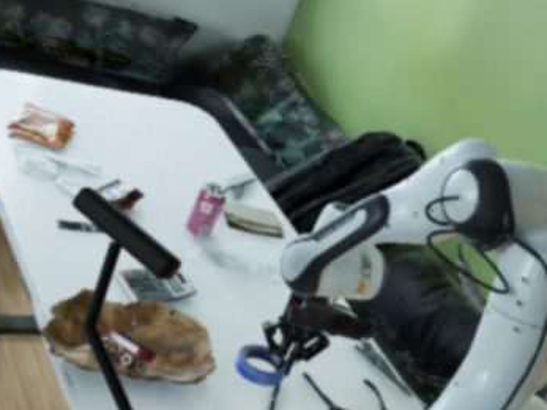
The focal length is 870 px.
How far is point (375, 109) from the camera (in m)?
3.065
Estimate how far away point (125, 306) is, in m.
1.671
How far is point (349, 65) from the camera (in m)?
3.215
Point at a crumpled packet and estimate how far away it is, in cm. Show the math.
Pixel: (63, 130)
Edge pixels: (12, 118), (74, 134)
Span in the image = sqrt((74 - 12)^2 + (134 - 118)^2) = 64 px
Actual span ≈ 15.2 cm
Depth = focal length * actual span / span in the image = 870 * 15.2 / 64 = 206.6 cm
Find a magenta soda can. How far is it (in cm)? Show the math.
Pixel: (202, 219)
Edge pixels: (196, 234), (217, 183)
Span in the image = sqrt((217 - 196)^2 + (234 - 183)^2) = 55 px
Actual span ≈ 13.3 cm
Depth = focal length * actual span / span in the image = 870 * 13.3 / 55 = 210.4 cm
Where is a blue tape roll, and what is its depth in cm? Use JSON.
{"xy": [256, 350], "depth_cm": 164.5}
